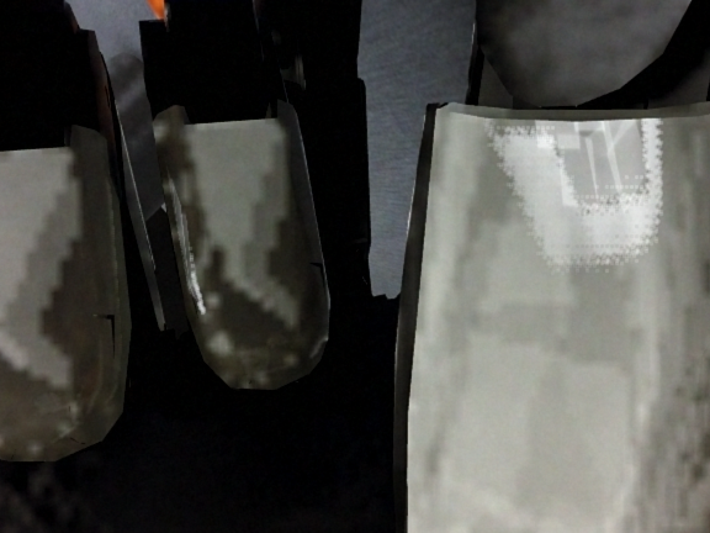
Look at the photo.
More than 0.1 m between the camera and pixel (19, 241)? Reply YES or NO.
NO
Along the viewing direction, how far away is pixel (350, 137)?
0.109 m
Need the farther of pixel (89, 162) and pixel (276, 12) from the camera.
pixel (276, 12)
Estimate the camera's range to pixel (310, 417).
0.089 m
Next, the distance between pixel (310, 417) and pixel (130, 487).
0.025 m
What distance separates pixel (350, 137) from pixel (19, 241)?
0.063 m
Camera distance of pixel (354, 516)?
0.079 m
